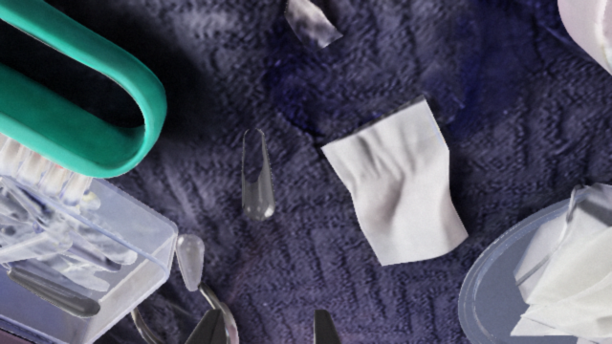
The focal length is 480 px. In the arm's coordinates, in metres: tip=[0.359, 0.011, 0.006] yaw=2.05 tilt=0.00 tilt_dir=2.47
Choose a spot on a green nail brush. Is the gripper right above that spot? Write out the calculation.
Green nail brush: at (23, 107)
Spot straight below the gripper: (278, 189)
Gap right in the image: about -0.064 m
Gap up in the image: about 0.040 m
Image right, in the arm's axes = (cos(yaw), sin(yaw)) = (cos(2.05), sin(2.05)) = (-0.461, 0.887)
Image up, in the arm's axes = (-sin(yaw), cos(yaw)) = (-0.887, -0.461)
Move = gap right * image right + gap up * image up = -0.064 * (-0.461, 0.887) + 0.040 * (-0.887, -0.461) = (-0.006, -0.075) m
New position = tip + move = (0.359, 0.011) + (-0.006, -0.075) = (0.353, -0.064) m
Length of the move = sqrt((-0.006)^2 + (-0.075)^2) = 0.075 m
Lined up (within 0.02 m)? 0.075 >= 0.02, so no
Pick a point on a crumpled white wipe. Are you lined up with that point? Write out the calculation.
Crumpled white wipe: at (398, 171)
Spot straight below the gripper: (278, 189)
Gap right in the image: about 0.038 m
Gap up in the image: about 0.008 m
Image right, in the arm's axes = (cos(yaw), sin(yaw)) = (cos(2.05), sin(2.05)) = (-0.461, 0.887)
Image up, in the arm's axes = (-sin(yaw), cos(yaw)) = (-0.887, -0.461)
Move = gap right * image right + gap up * image up = 0.038 * (-0.461, 0.887) + 0.008 * (-0.887, -0.461) = (-0.025, 0.030) m
New position = tip + move = (0.359, 0.011) + (-0.025, 0.030) = (0.334, 0.041) m
Length of the move = sqrt((-0.025)^2 + 0.030^2) = 0.039 m
Lined up (within 0.02 m)? 0.039 >= 0.02, so no
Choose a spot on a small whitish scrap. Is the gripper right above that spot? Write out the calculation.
Small whitish scrap: at (297, 13)
Spot straight below the gripper: (278, 189)
Gap right in the image: about 0.007 m
Gap up in the image: about 0.059 m
Image right, in the arm's axes = (cos(yaw), sin(yaw)) = (cos(2.05), sin(2.05)) = (-0.461, 0.887)
Image up, in the arm's axes = (-sin(yaw), cos(yaw)) = (-0.887, -0.461)
Move = gap right * image right + gap up * image up = 0.007 * (-0.461, 0.887) + 0.059 * (-0.887, -0.461) = (-0.056, -0.021) m
New position = tip + move = (0.359, 0.011) + (-0.056, -0.021) = (0.303, -0.010) m
Length of the move = sqrt((-0.056)^2 + (-0.021)^2) = 0.060 m
Lined up (within 0.02 m)? 0.060 >= 0.02, so no
